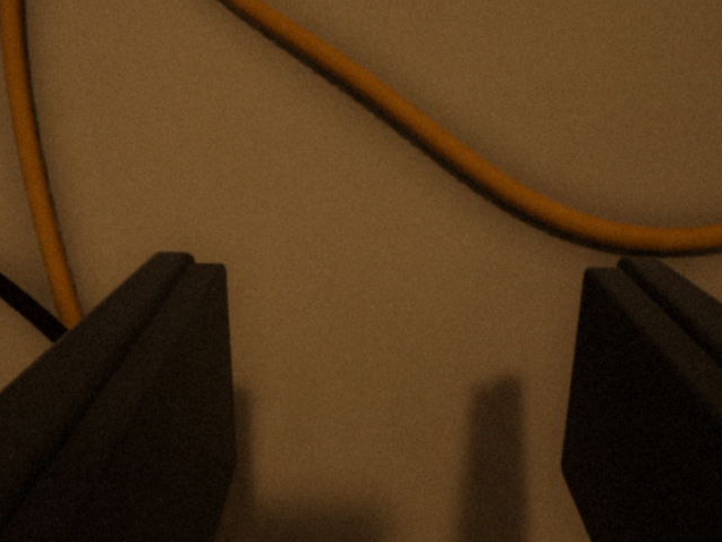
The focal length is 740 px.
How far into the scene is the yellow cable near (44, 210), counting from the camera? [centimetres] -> 11.8 cm.
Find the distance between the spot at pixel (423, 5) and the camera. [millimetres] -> 117 mm.
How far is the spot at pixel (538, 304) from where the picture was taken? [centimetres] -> 11.2 cm.
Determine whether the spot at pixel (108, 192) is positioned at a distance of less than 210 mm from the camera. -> Yes.
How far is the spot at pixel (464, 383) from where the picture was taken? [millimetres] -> 113 mm.
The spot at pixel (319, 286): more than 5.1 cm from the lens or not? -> Yes.
